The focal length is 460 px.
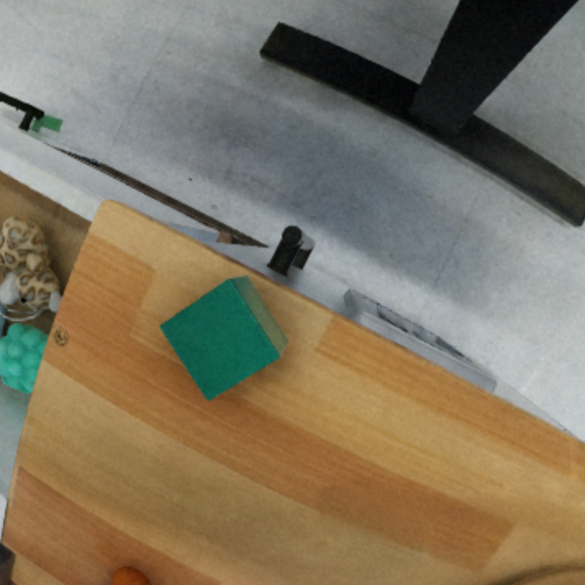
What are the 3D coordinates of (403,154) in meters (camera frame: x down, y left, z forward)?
(-0.225, -0.177, 0.714)

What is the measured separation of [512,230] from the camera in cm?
70.6

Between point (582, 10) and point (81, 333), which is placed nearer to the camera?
point (81, 333)

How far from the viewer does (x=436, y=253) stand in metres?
0.721

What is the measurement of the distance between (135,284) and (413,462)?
0.132 metres

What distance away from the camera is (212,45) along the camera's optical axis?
0.730m

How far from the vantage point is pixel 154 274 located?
0.177 m

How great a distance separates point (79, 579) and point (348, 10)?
0.841m

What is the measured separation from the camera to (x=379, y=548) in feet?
0.581

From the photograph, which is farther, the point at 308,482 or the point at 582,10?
the point at 582,10

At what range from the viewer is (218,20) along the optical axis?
725 millimetres

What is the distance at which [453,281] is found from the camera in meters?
0.722

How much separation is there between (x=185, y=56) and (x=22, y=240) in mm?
627

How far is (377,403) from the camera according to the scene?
0.566 feet

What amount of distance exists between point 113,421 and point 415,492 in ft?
0.428

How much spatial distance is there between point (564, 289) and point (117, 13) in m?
0.964

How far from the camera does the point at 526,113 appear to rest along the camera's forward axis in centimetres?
68.6

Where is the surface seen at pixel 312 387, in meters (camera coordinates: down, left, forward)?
(0.036, -0.007, 0.175)

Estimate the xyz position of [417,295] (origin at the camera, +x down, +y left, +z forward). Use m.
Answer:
(0.004, -0.200, 0.730)

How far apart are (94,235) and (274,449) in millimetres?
114

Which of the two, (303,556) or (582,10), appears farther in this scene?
(582,10)
